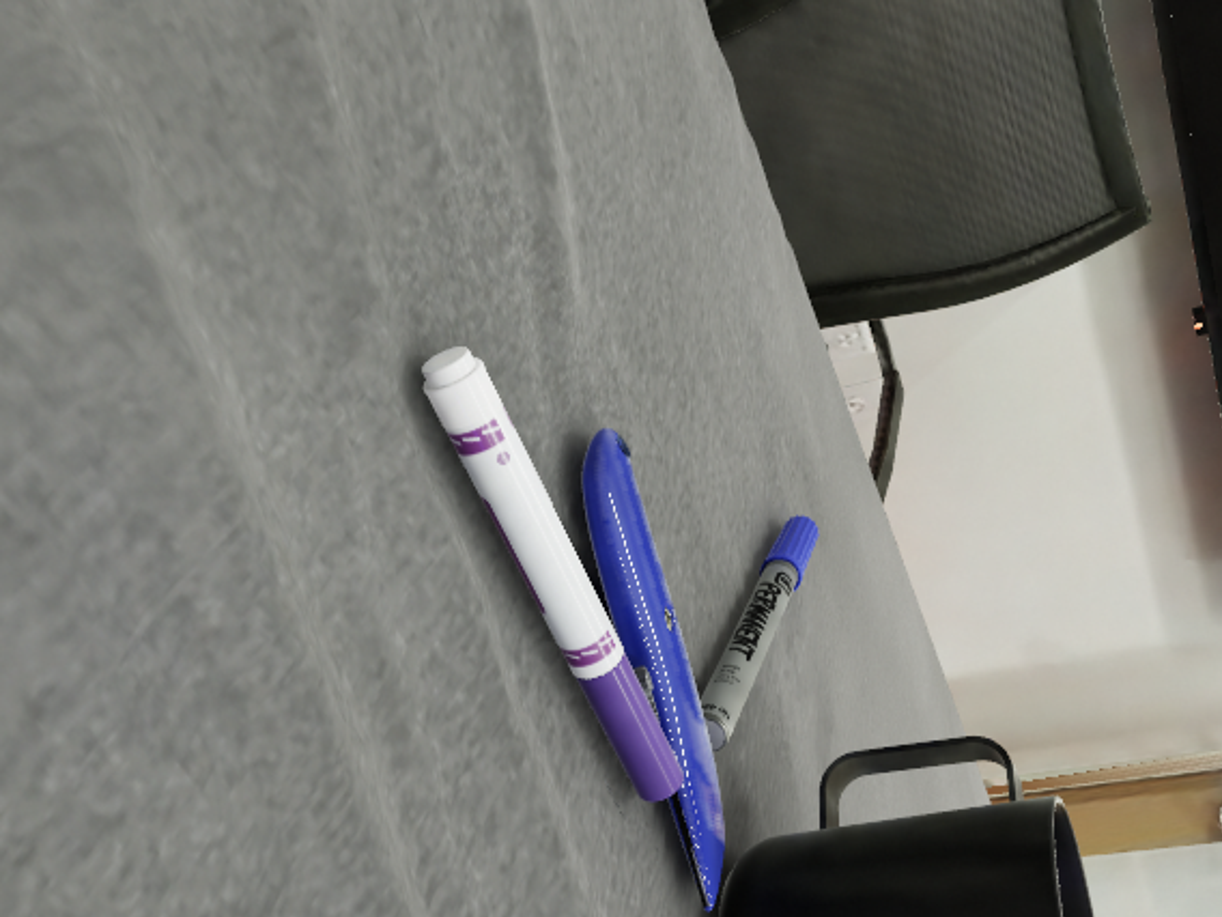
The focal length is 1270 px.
Depth comparison of the white marker at pixel (545, 565) and the blue utility knife at pixel (698, 803): the farther is the blue utility knife.
